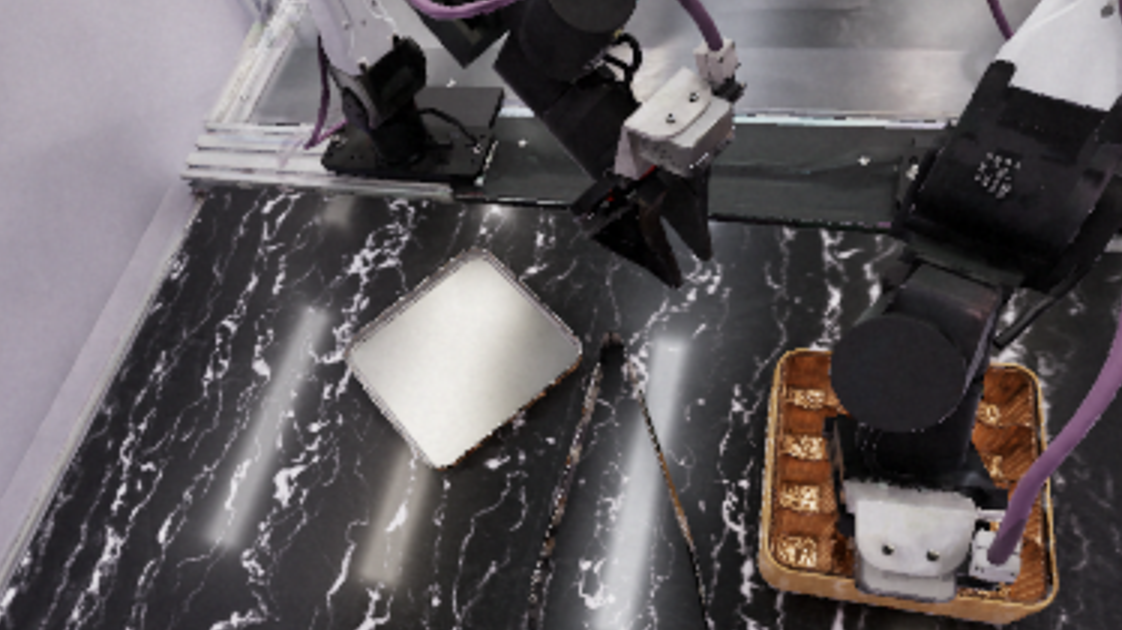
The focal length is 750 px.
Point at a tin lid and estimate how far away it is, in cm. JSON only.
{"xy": [475, 316], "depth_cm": 76.0}
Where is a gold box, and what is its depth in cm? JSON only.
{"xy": [835, 586], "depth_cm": 53.8}
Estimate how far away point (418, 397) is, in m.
0.735
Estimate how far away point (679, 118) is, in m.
0.418
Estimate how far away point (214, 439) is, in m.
0.771
